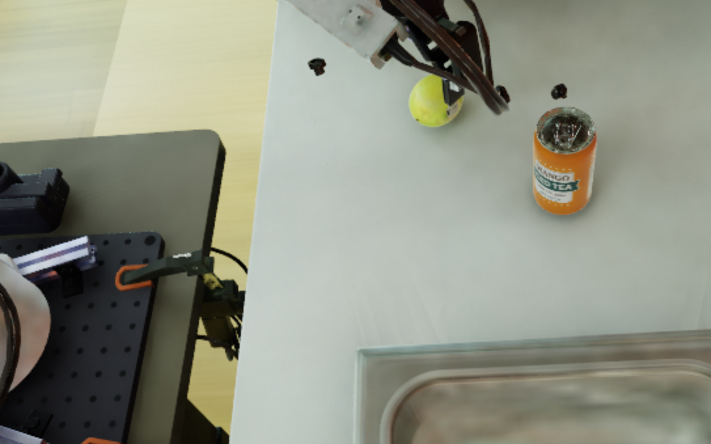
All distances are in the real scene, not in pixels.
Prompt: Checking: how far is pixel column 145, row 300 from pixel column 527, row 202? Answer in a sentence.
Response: Between pixel column 145, row 300 and pixel column 527, row 202, the distance is 40.5 centimetres.

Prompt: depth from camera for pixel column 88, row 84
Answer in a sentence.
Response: In this image, the depth of pixel column 88, row 84 is roughly 229.1 centimetres.

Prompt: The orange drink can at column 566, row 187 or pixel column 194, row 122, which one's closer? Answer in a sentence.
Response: Of pixel column 194, row 122 and the orange drink can at column 566, row 187, the shallower in depth is the orange drink can at column 566, row 187.

